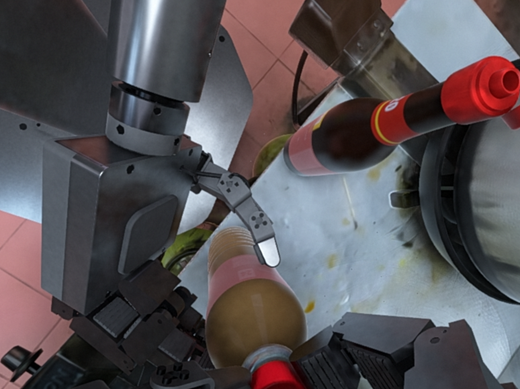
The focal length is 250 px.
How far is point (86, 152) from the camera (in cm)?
11.6
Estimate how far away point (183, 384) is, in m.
0.096
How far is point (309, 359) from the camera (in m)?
0.117
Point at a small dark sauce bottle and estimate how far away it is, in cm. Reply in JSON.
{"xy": [355, 134], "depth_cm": 20.5}
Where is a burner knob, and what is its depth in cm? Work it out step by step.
Location: (14, 357)
Edges: (16, 345), (30, 374)
Apparent span = √((30 - 16)² + (374 - 345)²) = 32 px
Physical span ≈ 3.7 cm
Distance = focal length × physical span / apparent span = 250 × 3.7 / 32 = 28.9 cm
